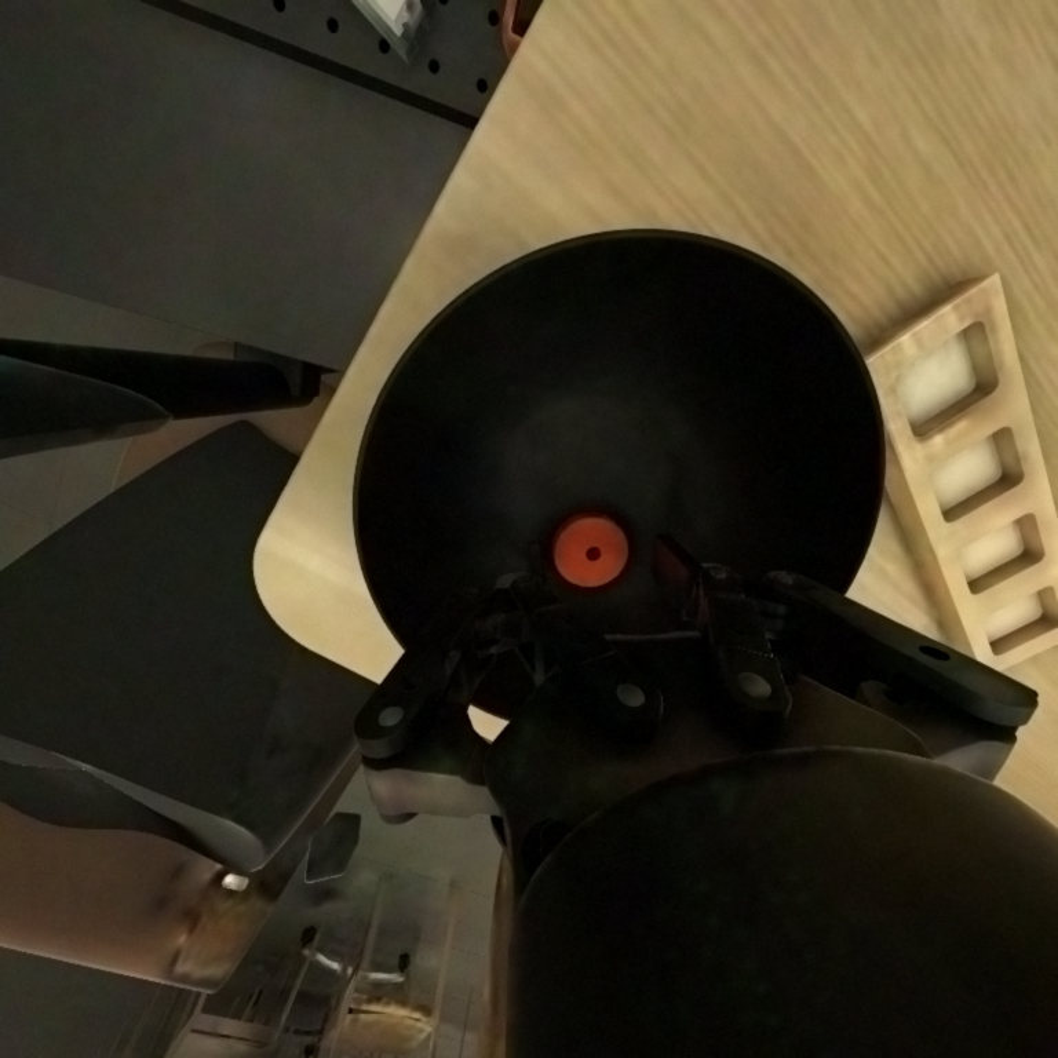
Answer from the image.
Looking at the picture, what's the actual width of the red disc, in mm?

36 millimetres

Could you estimate how far the red disc is from the camera, in mm?

179 millimetres

